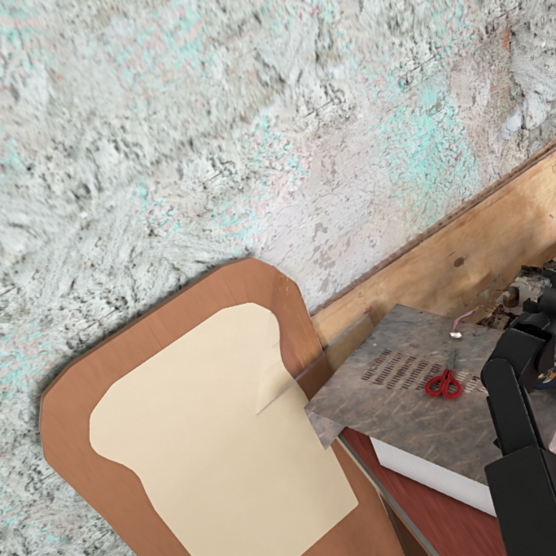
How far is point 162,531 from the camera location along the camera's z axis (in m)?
1.31

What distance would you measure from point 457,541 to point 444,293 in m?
0.58

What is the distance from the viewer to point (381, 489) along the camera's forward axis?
1.19 meters

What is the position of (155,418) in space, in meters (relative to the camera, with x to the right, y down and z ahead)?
(-0.221, 0.255, 1.207)

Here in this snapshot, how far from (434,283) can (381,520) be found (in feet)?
2.13

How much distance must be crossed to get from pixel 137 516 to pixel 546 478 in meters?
0.79

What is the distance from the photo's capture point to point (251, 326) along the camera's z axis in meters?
1.25

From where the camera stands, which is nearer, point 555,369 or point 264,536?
point 555,369

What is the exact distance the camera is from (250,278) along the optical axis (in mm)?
1209

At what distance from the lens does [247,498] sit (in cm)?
139.4

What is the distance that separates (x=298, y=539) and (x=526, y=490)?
845mm

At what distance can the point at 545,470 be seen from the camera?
0.79m

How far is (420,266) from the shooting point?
141.9 centimetres

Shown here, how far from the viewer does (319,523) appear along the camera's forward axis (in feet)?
5.05

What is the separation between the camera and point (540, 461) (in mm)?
796

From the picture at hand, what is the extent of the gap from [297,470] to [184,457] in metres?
0.29

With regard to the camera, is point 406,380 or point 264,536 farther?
point 264,536

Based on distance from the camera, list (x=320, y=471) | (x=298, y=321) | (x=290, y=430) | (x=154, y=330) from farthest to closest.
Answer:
(x=320, y=471), (x=290, y=430), (x=298, y=321), (x=154, y=330)

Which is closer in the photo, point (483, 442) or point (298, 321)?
point (483, 442)

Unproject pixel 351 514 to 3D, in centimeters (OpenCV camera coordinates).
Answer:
(18.0, 57.6, 159.2)

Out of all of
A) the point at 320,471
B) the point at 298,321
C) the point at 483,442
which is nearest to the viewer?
the point at 483,442

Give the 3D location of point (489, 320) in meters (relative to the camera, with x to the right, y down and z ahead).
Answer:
(0.434, 0.087, 1.309)

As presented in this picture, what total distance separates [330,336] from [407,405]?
0.28 metres
